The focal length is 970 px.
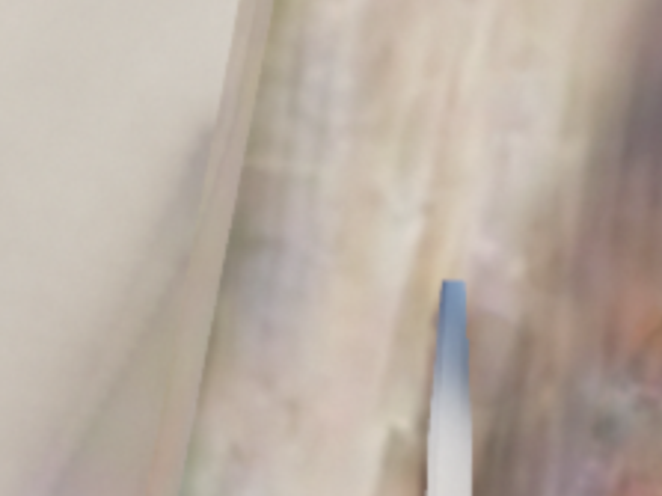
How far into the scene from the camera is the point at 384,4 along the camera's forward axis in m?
0.149

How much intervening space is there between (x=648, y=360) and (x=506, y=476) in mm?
29

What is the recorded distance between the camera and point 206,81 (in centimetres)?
13.8

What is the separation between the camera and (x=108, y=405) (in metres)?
0.144

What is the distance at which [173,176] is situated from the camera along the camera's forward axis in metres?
0.140

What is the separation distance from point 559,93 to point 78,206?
70 mm

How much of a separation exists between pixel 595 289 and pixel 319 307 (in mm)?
43

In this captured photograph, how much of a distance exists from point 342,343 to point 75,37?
5.7cm

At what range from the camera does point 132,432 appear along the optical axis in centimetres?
14.4

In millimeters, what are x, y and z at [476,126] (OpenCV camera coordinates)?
(22, -19, 147)

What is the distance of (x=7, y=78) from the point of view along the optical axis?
0.144 meters

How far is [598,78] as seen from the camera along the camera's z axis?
14.3 centimetres

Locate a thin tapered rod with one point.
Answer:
(452, 310)

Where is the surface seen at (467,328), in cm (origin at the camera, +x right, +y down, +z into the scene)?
(2.1, 1.2, 15.0)

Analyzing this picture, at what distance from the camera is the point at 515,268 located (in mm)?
147
